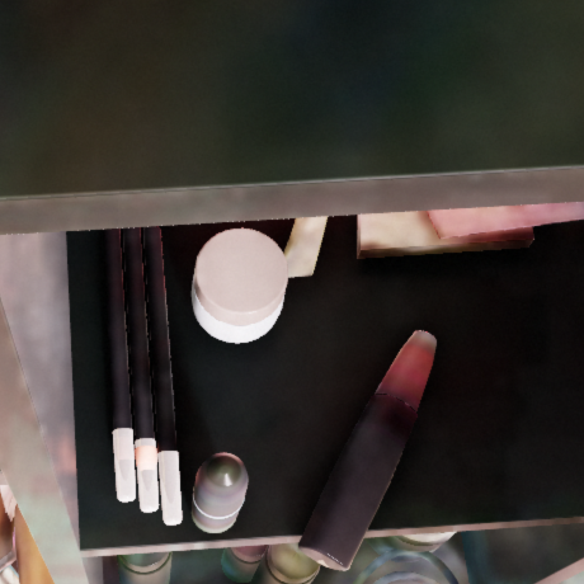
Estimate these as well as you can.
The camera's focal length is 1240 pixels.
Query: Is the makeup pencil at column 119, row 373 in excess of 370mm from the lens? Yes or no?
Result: Yes
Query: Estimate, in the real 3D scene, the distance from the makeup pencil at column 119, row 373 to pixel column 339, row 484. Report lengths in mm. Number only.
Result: 105
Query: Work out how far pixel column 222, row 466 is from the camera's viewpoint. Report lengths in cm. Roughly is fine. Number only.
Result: 45
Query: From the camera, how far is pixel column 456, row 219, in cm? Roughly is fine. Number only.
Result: 57
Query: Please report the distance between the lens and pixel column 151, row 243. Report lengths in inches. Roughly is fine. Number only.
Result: 22
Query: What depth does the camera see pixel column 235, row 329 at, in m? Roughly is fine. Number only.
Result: 0.53
